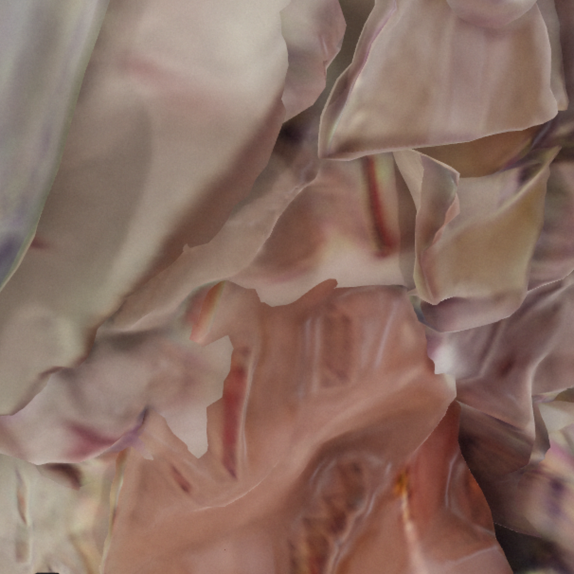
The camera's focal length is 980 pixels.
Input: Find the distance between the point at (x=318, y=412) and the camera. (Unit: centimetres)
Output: About 21.7 centimetres.
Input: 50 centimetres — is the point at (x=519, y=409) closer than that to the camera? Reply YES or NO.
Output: YES.
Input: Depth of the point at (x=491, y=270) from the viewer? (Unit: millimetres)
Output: About 198 millimetres.
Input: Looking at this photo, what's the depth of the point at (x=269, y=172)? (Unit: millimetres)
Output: About 176 millimetres.
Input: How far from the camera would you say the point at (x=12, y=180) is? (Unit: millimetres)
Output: About 154 millimetres.
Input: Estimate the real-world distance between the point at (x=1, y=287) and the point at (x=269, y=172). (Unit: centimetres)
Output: About 5.0 centimetres.
